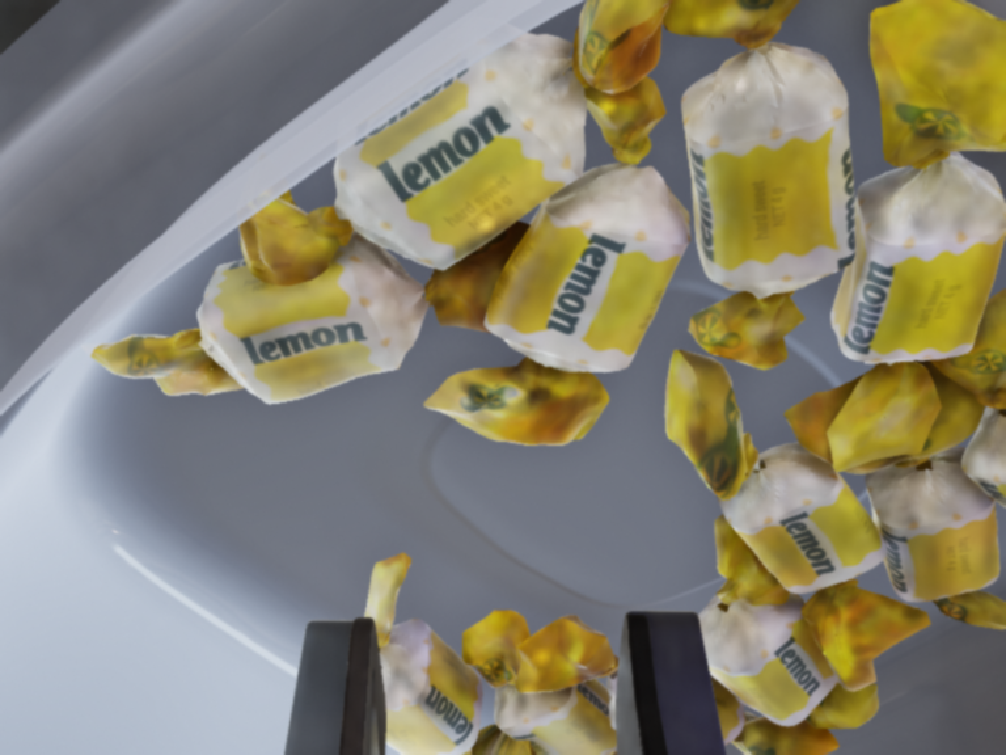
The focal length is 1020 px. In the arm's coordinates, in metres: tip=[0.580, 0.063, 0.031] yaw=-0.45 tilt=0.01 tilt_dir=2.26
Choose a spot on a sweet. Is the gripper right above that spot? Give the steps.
Sweet: pixel (592, 256)
Where the gripper would land: (503, 449)
Gap right in the image ≈ 0.009 m
Gap up in the image ≈ 0.037 m
Image right, in the arm's axes = (cos(yaw), sin(yaw)) = (cos(-0.45), sin(-0.45)) = (0.900, -0.435)
Image up, in the arm's axes = (-sin(yaw), cos(yaw)) = (0.435, 0.900)
Move = gap right * image right + gap up * image up = 0.009 * (0.900, -0.435) + 0.037 * (0.435, 0.900) = (0.024, 0.029) m
Goal = tip + move = (0.580, 0.063) + (0.024, 0.029) = (0.604, 0.092) m
Distance to move = sqrt(0.024^2 + 0.029^2) = 0.038 m
Lined up (within 0.02 m)? 0.038 >= 0.02, so no
